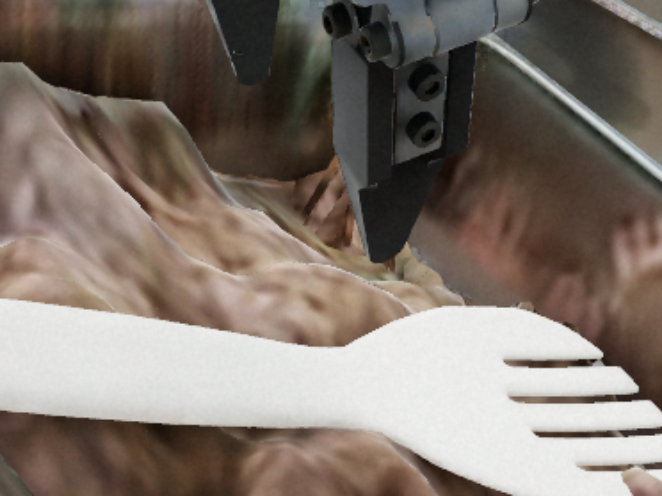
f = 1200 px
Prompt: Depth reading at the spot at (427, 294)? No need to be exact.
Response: 45cm.

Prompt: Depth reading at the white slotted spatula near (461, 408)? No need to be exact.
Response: 36cm.

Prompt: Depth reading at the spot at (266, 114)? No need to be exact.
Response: 44cm.

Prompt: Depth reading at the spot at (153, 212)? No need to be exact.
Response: 36cm.

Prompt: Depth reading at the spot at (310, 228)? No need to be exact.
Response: 47cm.

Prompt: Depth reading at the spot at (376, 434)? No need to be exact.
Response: 32cm.

